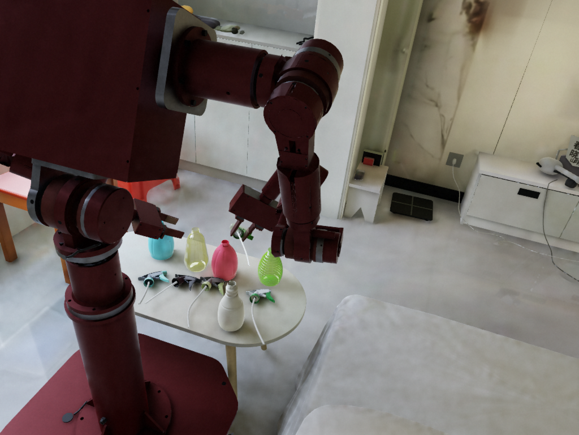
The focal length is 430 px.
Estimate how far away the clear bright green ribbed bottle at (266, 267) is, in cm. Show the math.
Real size ≈ 8.3 cm
Edges: (257, 267), (282, 267)
Size in pixels = 282 − 257 = 25 px
Depth = focal length × real size / size in pixels = 430 × 8.3 / 25 = 142.8 cm
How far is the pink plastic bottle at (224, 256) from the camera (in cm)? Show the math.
Real size ≈ 14.2 cm
Edges: (224, 239), (224, 280)
Size in pixels = 280 − 239 = 41 px
Depth = focal length × real size / size in pixels = 430 × 14.2 / 41 = 148.9 cm
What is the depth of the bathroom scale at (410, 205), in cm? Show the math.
Real size ≈ 26.7 cm
Edges: (391, 202), (432, 211)
Size in pixels = √((432 − 391)² + (211 − 202)²) = 42 px
Depth = focal length × real size / size in pixels = 430 × 26.7 / 42 = 273.4 cm
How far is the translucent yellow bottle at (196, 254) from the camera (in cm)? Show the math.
Real size ≈ 16.0 cm
Edges: (196, 227), (196, 272)
Size in pixels = 272 − 227 = 45 px
Depth = focal length × real size / size in pixels = 430 × 16.0 / 45 = 152.9 cm
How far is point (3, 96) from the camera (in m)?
0.737
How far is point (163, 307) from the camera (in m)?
1.346
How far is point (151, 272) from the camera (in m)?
1.475
